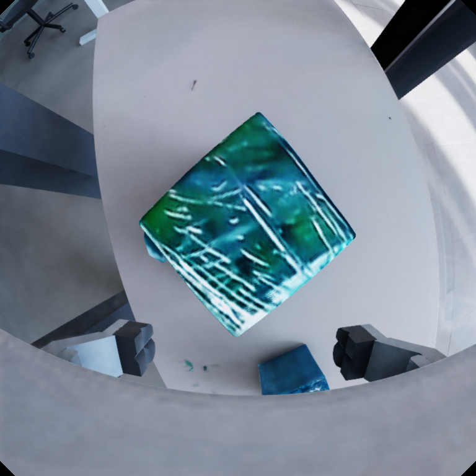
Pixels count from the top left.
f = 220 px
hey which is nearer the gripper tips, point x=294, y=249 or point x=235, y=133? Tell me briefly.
closer: point x=294, y=249

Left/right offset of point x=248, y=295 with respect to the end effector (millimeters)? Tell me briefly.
Around 2mm to the right.

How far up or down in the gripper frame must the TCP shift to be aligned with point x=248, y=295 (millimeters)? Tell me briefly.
Jog 13mm up.

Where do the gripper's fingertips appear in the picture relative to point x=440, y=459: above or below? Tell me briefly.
In the picture, the gripper's fingertips are above point x=440, y=459.

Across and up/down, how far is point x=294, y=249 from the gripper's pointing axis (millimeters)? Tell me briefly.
The gripper should go 25mm to the right and 37mm up.

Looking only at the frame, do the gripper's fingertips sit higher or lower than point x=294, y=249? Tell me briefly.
In the frame, the gripper's fingertips appear lower than point x=294, y=249.

